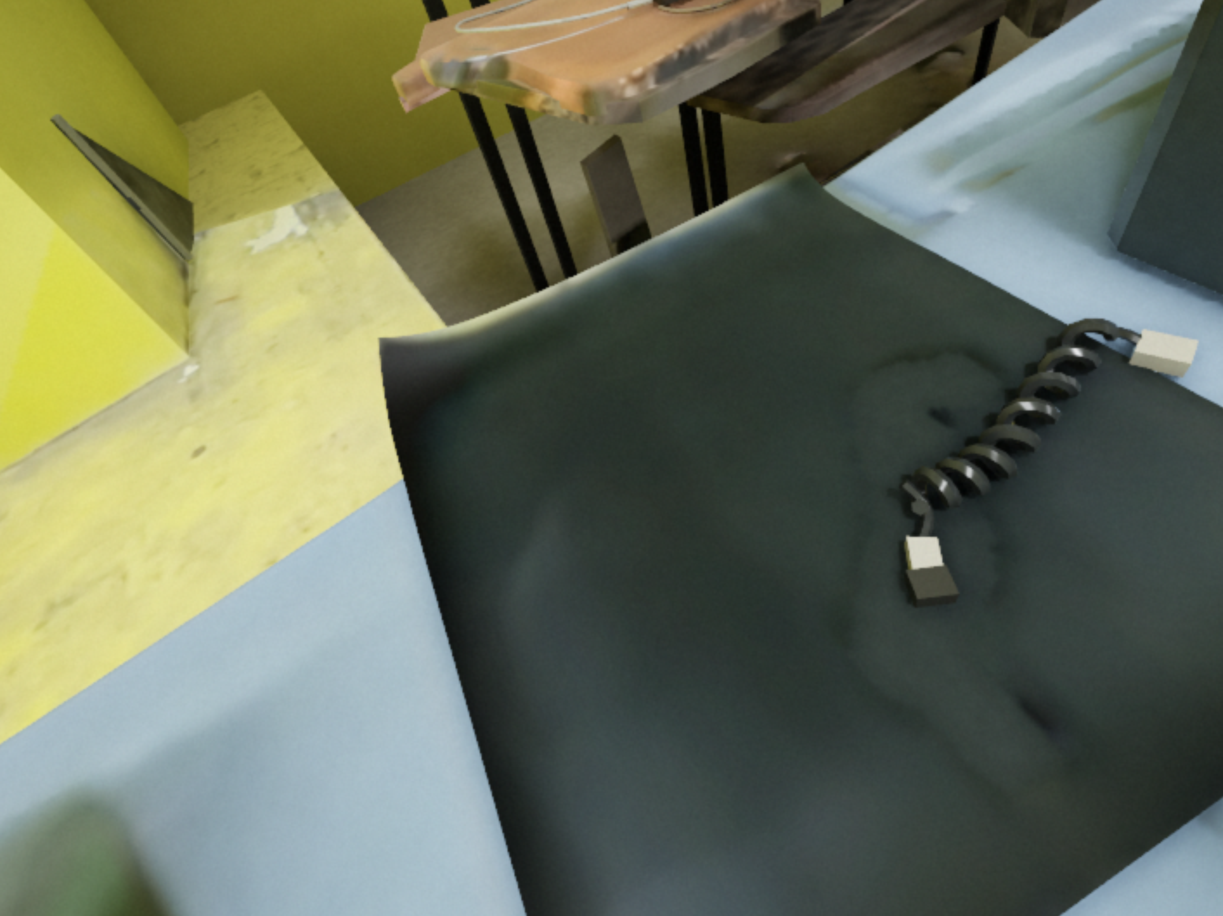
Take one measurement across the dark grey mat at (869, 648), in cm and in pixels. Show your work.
True span ≈ 28.9 cm
Edges: (590, 268), (1063, 912)
Apparent span = √((1063 − 590)² + (912 − 268)²) = 799 px
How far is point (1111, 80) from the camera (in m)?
0.359
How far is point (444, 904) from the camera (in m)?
0.175
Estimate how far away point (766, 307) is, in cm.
30.1
